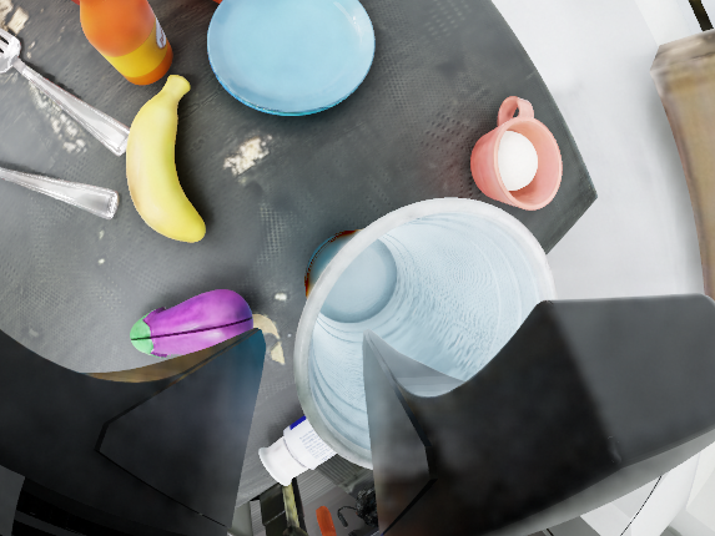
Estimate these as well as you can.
point (529, 278) along-axis distance ahead of gripper (inches) ... 0.3
the fork @ (100, 202) camera range (inches) ... 7.1
L/R of the fork @ (100, 202) w.r.t. gripper ... left
remaining stroke from fingertips to the pink cup @ (481, 162) (inches) ... 4.7
the orange bottle @ (131, 45) offset from gripper (L/R) (inches; use signs: + is right) ... -3.4
TCP approach offset of the yellow banana toy @ (150, 197) (inches) ... 2.6
lateral gap from the jaws to the pink cup @ (481, 162) (inches; count right as positive) ... 3.8
